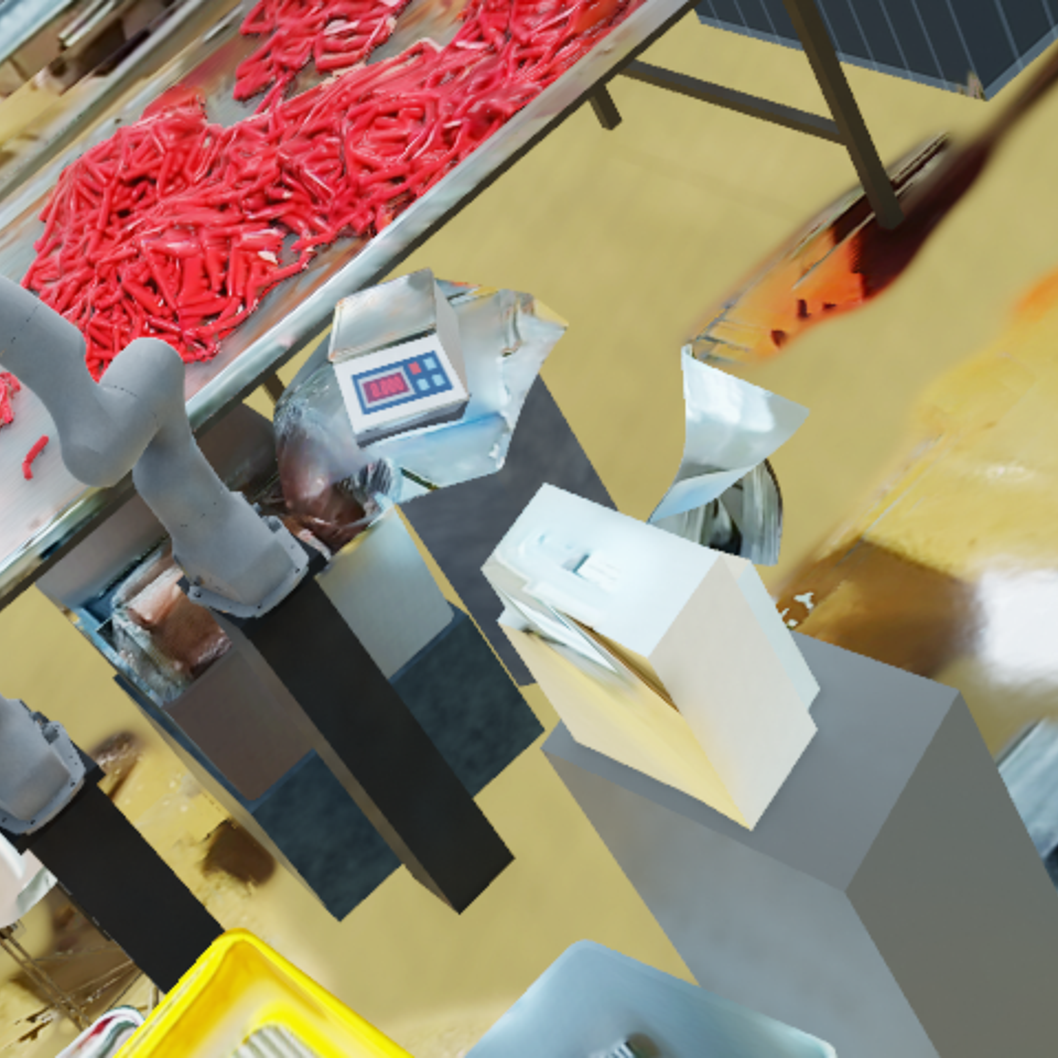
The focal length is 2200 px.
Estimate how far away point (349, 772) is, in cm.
358.5
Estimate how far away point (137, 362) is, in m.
3.19
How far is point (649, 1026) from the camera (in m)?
3.34
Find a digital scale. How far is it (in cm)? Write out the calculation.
Position in the image: (395, 362)
Opposite edges: (335, 371), (458, 330)
Span in pixels = sqrt((458 - 335)^2 + (371 - 330)^2) = 130 px
True span ≈ 22.0 cm
Distance from the camera = focal length * true span / span in pixels = 2200 * 22.0 / 130 = 372.3 cm
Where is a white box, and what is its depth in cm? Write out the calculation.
Position in the image: (686, 620)
Opposite edges: (487, 560), (817, 729)
Span in pixels = sqrt((817 - 487)^2 + (729 - 560)^2) = 371 px
True span ≈ 46.1 cm
Distance from the camera = focal length * true span / span in pixels = 2200 * 46.1 / 371 = 273.4 cm
